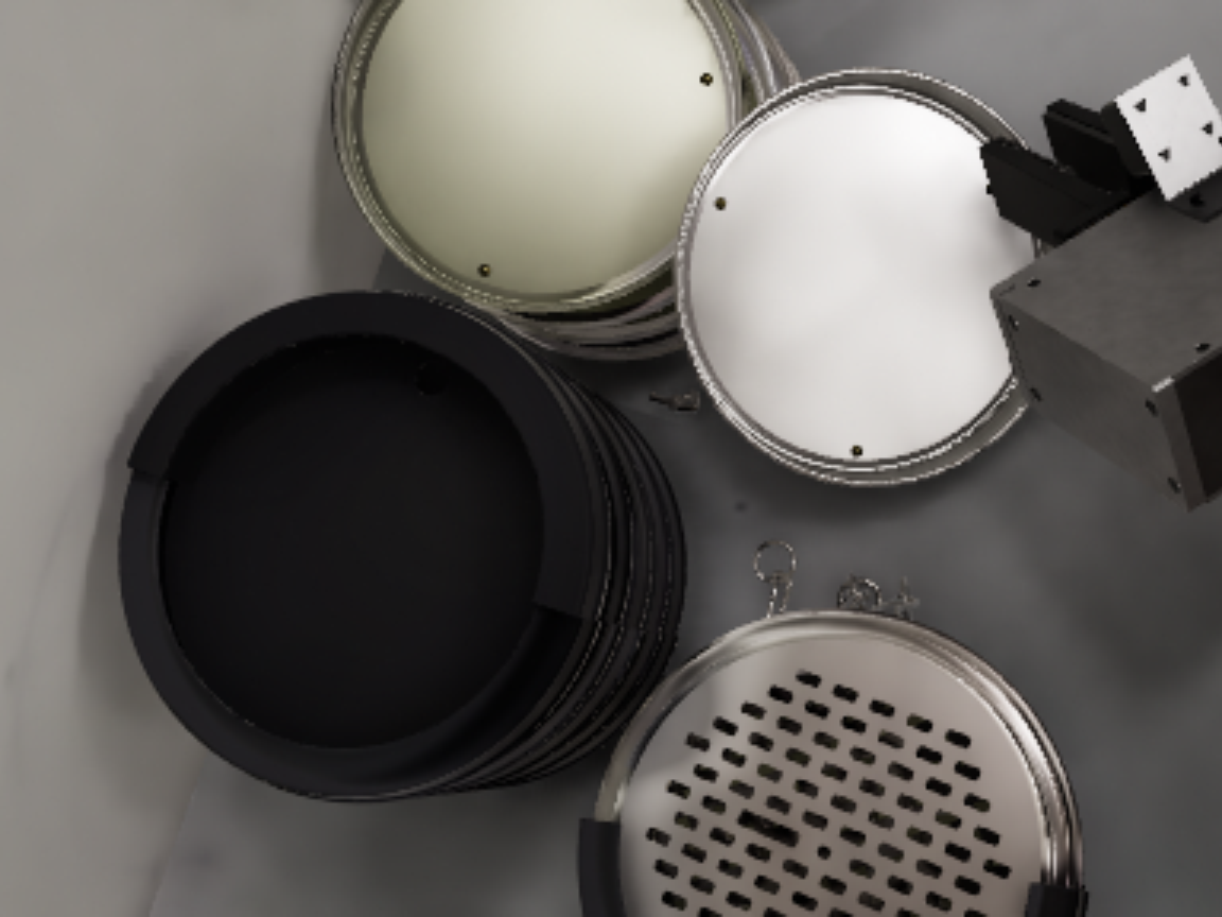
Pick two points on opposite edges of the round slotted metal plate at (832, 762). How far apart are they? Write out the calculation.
Real span ≈ 13.9 cm
Opposite edges: (611, 762), (1062, 762)
Span in pixels = 1062 - 611 = 451 px
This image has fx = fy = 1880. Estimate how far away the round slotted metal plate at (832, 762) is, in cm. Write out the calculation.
Depth = focal length * real span / span in pixels = 1880 * 13.9 / 451 = 57.9 cm
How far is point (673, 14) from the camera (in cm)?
66.5
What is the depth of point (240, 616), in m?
0.590
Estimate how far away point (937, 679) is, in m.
0.567
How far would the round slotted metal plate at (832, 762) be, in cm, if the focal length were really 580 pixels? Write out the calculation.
Depth = focal length * real span / span in pixels = 580 * 13.9 / 451 = 17.9 cm
